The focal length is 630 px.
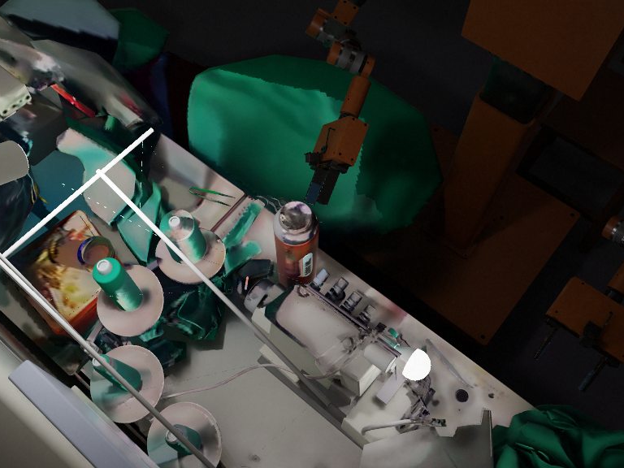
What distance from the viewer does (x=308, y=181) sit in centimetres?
168.4

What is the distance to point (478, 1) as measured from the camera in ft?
3.97

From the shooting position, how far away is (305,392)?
1.27 meters

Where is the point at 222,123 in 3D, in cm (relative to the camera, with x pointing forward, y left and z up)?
(178.1, 25.3, 31.3)

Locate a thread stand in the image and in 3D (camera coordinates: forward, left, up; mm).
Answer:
(210,449), at (1019, 165, -348)

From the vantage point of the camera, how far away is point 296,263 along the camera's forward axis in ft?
4.07

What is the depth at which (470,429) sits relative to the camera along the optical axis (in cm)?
115.9

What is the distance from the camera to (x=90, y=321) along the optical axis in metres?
1.30

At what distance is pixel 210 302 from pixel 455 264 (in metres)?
0.91

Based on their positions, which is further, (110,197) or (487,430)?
(110,197)

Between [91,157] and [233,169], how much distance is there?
442mm

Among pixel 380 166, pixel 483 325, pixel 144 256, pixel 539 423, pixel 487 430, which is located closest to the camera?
pixel 487 430

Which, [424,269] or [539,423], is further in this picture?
[424,269]

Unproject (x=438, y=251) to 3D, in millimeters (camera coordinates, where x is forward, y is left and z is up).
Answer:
(1969, -390, -54)

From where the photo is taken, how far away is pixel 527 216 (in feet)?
6.64

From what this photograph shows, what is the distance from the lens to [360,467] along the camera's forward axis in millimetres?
1137

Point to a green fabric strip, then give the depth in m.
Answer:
[242,249], 1.429 m

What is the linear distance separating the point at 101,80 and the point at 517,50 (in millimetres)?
992

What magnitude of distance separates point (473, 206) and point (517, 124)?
0.38 metres
